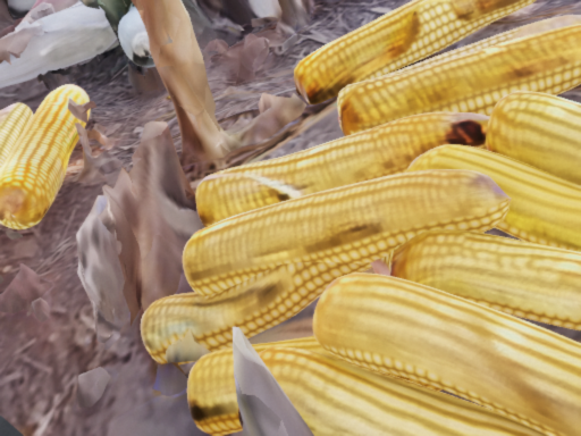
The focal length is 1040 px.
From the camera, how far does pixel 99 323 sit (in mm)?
773

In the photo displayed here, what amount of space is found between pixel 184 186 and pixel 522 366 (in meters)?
0.389

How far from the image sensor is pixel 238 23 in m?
1.162

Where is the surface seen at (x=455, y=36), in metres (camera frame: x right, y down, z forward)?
(0.142, -0.155, 0.893)

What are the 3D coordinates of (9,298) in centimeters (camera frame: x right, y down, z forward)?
(-22.6, 6.4, 83.7)

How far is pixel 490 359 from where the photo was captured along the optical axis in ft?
1.688

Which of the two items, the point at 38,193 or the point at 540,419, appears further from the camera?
the point at 38,193

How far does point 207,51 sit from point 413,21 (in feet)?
0.986

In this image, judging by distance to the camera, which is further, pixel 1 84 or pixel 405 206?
pixel 1 84

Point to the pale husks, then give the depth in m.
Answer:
[97, 282], 0.750 m

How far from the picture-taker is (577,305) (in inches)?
21.70

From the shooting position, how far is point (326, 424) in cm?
52.9

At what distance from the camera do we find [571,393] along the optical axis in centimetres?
49.9

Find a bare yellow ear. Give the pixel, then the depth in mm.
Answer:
(353,220), 625 mm

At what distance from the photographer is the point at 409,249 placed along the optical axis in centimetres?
60.7

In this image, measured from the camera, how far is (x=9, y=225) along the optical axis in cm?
91.0

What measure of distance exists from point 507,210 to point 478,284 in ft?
0.184

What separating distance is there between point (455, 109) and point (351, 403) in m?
0.282

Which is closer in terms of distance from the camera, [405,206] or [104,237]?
[405,206]

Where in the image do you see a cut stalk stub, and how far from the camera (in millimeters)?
[156, 13], 819 millimeters
